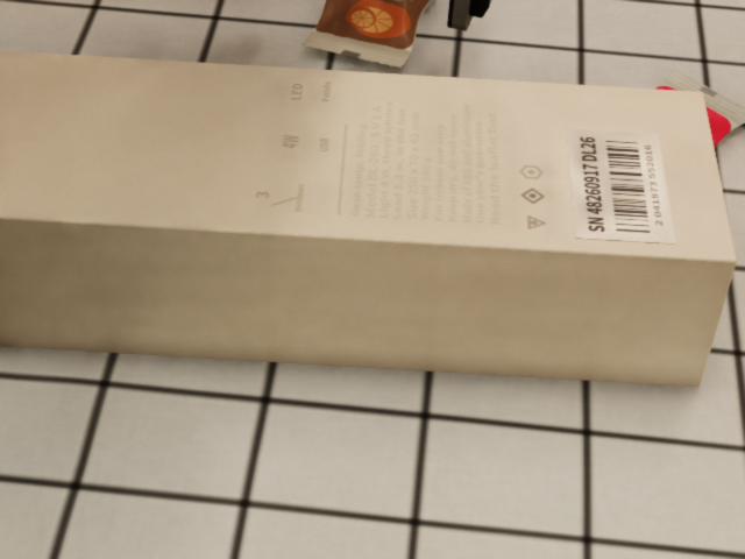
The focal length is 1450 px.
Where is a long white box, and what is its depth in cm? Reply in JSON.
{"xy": [198, 218], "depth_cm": 40.6}
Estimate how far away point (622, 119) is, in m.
0.446
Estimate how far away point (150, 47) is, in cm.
55.2
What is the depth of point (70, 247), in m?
0.410
